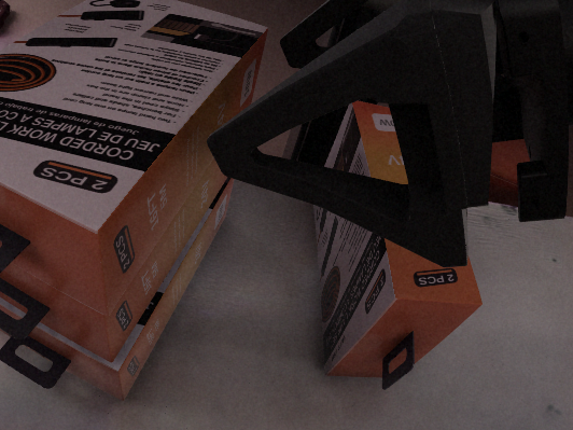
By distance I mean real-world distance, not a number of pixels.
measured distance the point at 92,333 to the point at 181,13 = 172 millimetres.
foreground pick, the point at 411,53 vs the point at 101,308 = The point at 411,53.
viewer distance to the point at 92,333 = 179 millimetres.
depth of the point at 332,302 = 294 millimetres.
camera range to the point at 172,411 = 241 millimetres.
